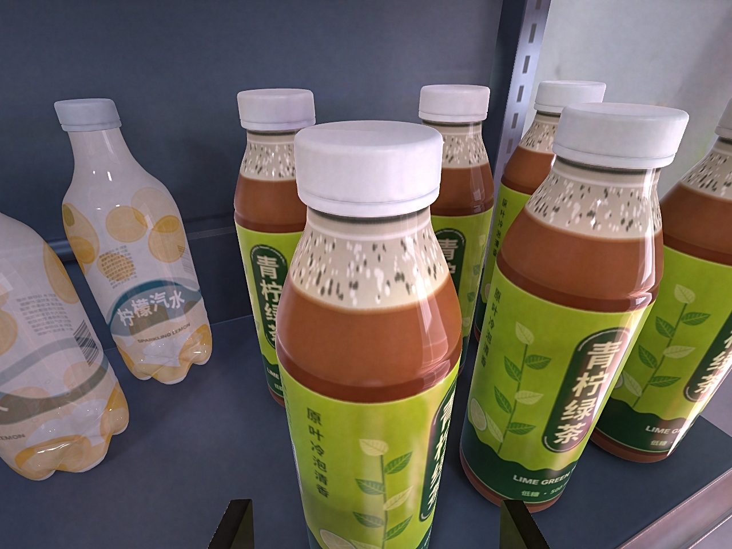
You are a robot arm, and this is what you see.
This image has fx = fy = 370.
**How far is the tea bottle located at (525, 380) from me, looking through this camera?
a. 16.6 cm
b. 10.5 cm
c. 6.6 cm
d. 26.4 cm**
a.

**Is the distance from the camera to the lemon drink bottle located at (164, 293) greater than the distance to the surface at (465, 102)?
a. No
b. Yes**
b.

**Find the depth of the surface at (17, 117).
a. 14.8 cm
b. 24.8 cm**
b.

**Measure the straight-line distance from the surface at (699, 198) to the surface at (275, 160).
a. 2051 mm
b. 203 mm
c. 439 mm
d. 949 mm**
b.

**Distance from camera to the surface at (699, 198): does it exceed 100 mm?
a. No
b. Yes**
b.

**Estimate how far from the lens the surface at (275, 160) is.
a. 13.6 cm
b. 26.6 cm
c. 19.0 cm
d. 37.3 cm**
c.

